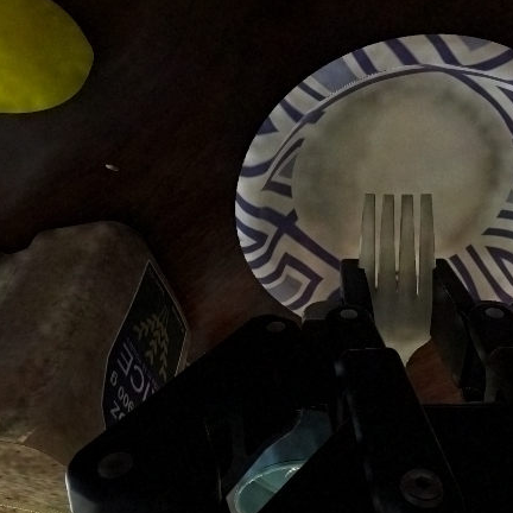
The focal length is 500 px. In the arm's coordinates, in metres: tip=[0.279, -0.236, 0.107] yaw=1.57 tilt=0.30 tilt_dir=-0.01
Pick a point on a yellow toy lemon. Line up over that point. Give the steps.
Yellow toy lemon: pixel (6, 59)
Where the gripper would land: (368, 166)
Error right in the image: about -0.127 m
Error up in the image: about 0.062 m
Image right, in the arm's axes = (cos(yaw), sin(yaw)) = (cos(1.57), sin(1.57)) = (0.001, 1.000)
Image up, in the arm's axes = (-sin(yaw), cos(yaw)) = (-1.000, 0.001)
Move = error right * image right + error up * image up = -0.127 * (0.001, 1.000) + 0.062 * (-1.000, 0.001) = (-0.062, -0.127) m
Target = tip + move = (0.279, -0.236) + (-0.062, -0.127) = (0.217, -0.363) m
Distance to move = sqrt((-0.062)^2 + (-0.127)^2) = 0.141 m
Lined up already (within 0.02 m)? 0.141 >= 0.02, so no
